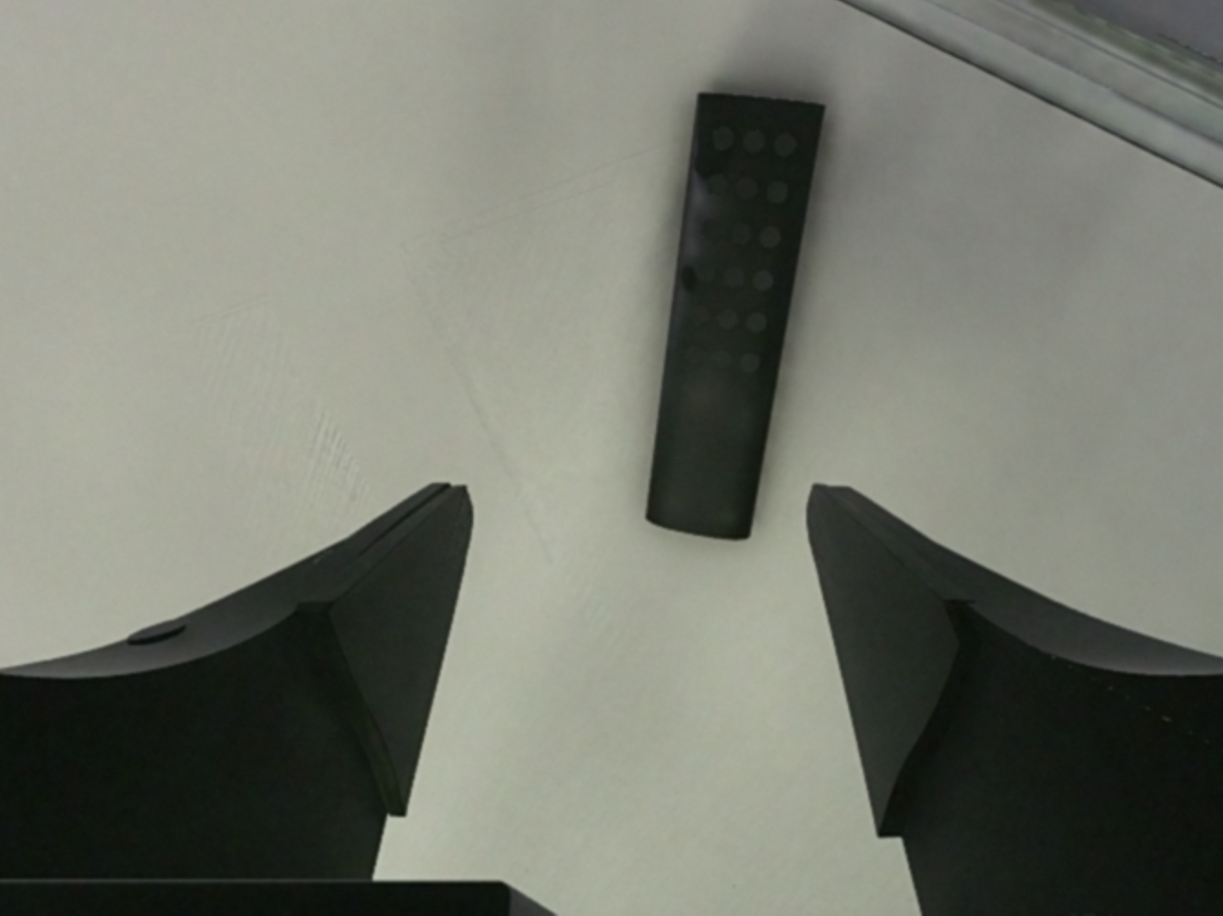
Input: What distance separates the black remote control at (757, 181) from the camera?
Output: 8.6 inches
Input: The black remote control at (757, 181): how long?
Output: 5.9 inches
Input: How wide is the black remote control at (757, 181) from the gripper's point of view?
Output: 1.6 inches
